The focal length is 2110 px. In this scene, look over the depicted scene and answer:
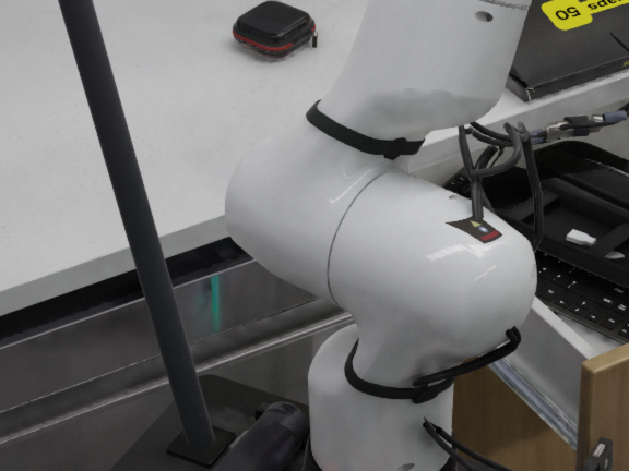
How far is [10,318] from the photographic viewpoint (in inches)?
77.45

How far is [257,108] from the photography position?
2.14 meters

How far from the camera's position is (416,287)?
4.759 ft

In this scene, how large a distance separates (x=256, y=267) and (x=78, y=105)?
277 millimetres

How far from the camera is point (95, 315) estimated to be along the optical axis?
1968mm

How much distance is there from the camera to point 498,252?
1445mm

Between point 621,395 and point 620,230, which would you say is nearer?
point 621,395

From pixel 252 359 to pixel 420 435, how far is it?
54.1 cm

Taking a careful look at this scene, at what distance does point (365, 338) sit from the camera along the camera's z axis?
151.3 centimetres

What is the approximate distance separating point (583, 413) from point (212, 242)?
41.3cm

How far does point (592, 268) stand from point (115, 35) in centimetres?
58.0

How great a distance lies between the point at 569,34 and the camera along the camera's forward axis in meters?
2.17

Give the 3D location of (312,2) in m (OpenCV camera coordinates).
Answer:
(-0.002, -0.257, 2.318)

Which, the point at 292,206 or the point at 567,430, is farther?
the point at 567,430

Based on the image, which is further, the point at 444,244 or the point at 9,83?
the point at 9,83

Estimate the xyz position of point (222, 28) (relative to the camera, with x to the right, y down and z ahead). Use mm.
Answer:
(-100, -224, 2278)

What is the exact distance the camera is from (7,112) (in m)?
2.15
